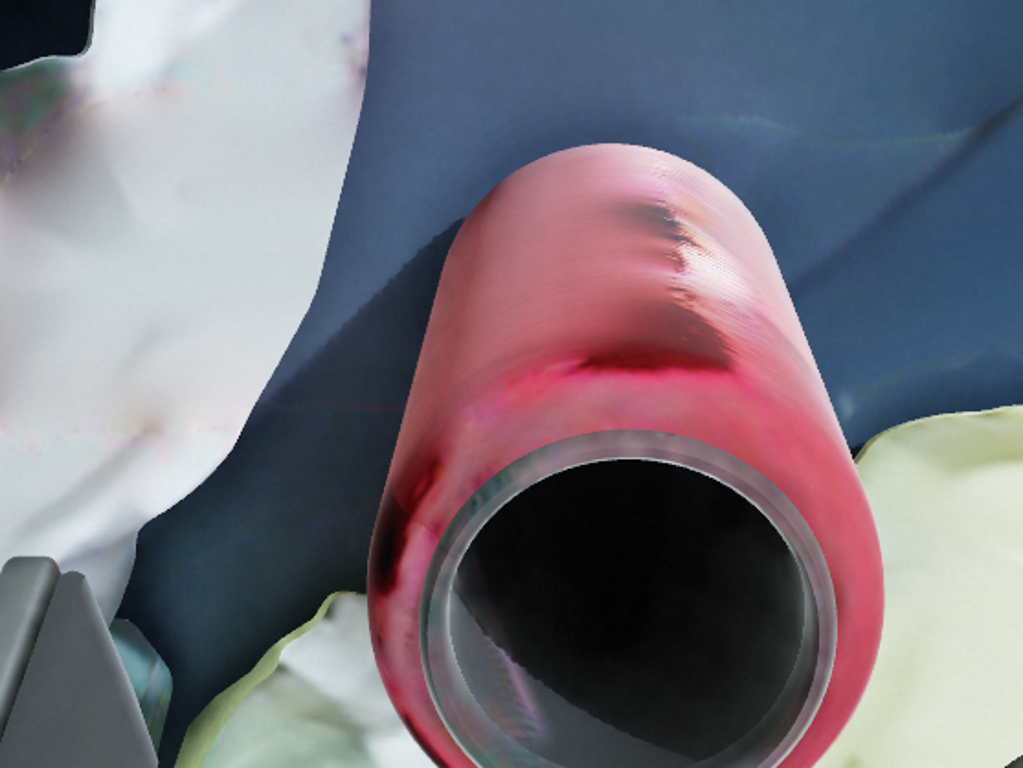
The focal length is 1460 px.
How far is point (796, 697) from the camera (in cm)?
12.1
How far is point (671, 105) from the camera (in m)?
0.25
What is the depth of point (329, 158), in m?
0.22
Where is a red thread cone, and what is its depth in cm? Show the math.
Pixel: (663, 406)
Opposite edges: (387, 474), (859, 474)
Span in the image = 859 - 387 = 472 px
Real span ≈ 4.0 cm
Depth = focal length · real span / span in the image = 1460 · 4.0 / 472 = 12.4 cm
